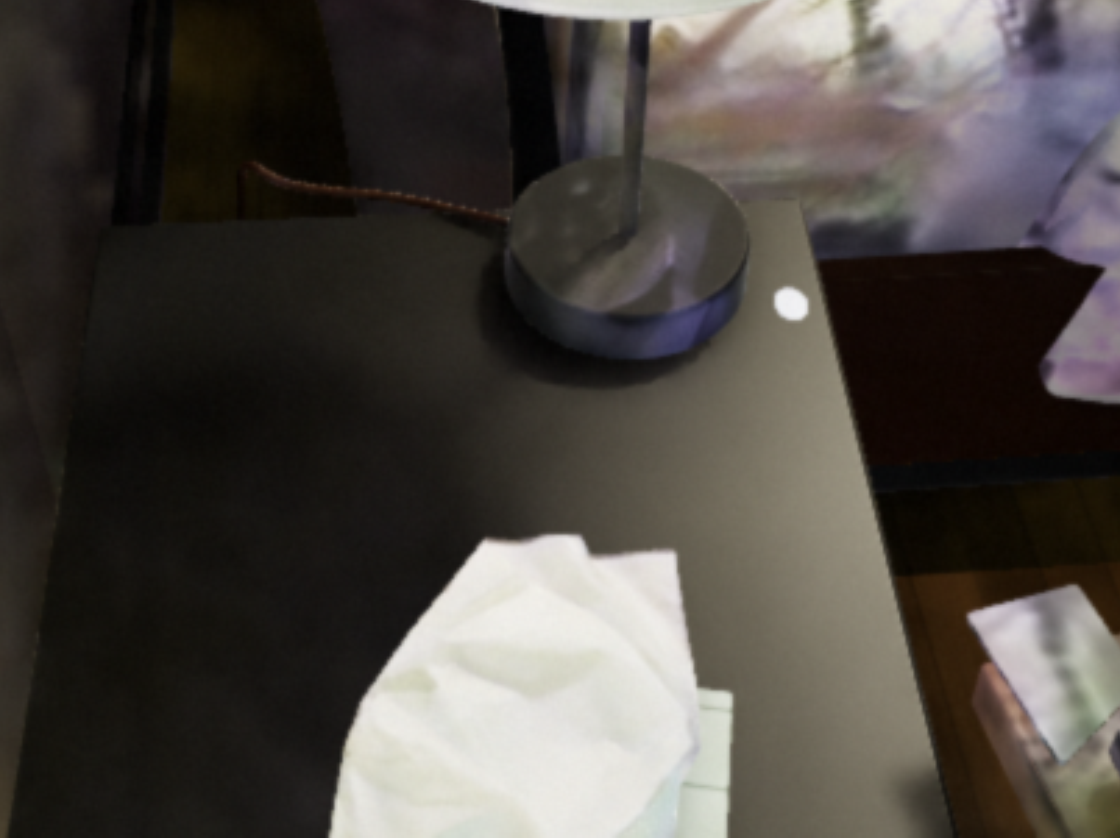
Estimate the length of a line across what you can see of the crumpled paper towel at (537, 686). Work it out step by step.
Real size: about 10.3 cm
Edges: (374, 686), (696, 686)
Size in pixels = 696 - 374 = 322 px
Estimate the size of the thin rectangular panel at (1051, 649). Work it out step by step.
Real size: about 5.9 cm
Edges: (1018, 599), (1103, 726)
Size in pixels = sqrt((1103 - 1018)^2 + (726 - 599)^2) = 153 px
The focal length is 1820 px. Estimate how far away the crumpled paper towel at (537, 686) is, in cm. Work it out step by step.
Depth = focal length * real size / size in pixels = 1820 * 10.3 / 322 = 58.2 cm
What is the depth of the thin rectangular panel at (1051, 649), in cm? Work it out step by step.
Depth = focal length * real size / size in pixels = 1820 * 5.9 / 153 = 70.2 cm
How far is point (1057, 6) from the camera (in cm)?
111.5
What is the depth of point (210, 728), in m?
0.732
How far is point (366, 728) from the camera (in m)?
0.574
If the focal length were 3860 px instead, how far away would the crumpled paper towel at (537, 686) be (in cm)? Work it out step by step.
Depth = focal length * real size / size in pixels = 3860 * 10.3 / 322 = 123.5 cm
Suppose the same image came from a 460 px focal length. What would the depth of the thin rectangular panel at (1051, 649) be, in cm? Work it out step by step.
Depth = focal length * real size / size in pixels = 460 * 5.9 / 153 = 17.7 cm
